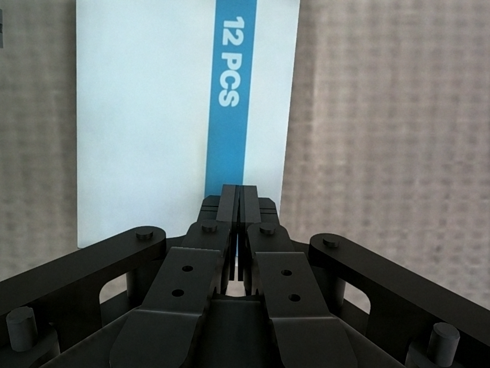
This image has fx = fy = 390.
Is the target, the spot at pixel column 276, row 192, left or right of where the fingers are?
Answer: right
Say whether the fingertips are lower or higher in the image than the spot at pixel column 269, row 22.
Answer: lower
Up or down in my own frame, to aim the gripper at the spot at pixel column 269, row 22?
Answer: up
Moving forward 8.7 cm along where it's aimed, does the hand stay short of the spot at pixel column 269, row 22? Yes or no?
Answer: no
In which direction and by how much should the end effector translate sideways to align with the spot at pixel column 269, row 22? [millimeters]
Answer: 13 mm right
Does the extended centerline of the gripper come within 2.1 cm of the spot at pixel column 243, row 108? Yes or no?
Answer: no
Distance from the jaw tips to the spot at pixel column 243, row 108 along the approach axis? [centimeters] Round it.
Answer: 4 cm
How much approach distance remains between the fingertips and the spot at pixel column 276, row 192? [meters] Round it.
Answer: 0.03 m
